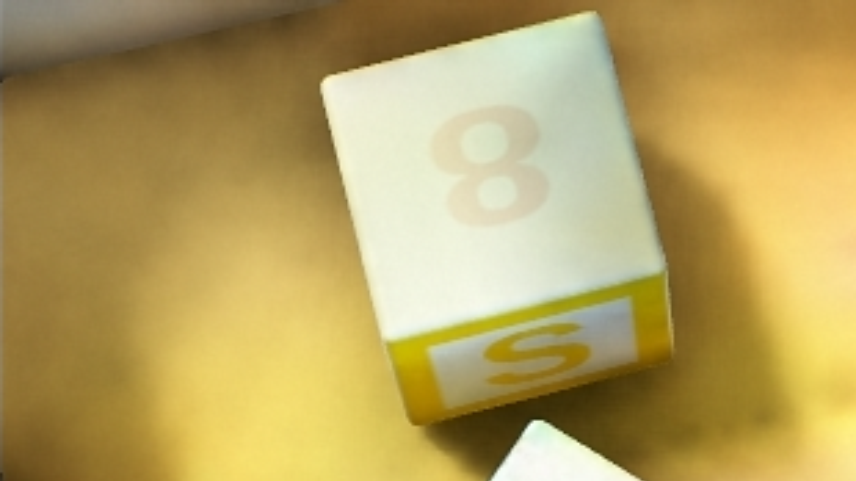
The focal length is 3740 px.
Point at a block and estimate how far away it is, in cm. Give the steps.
Pixel: (503, 230)
Edges: (459, 44), (546, 392)
Apparent size = √((546 − 459)² + (392 − 44)²) = 359 px
True size ≈ 3.9 cm
Depth = focal length × true size ÷ apparent size = 3740 × 3.9 ÷ 359 = 40.6 cm
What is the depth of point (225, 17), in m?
0.409
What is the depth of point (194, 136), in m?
0.408
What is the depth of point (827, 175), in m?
0.407
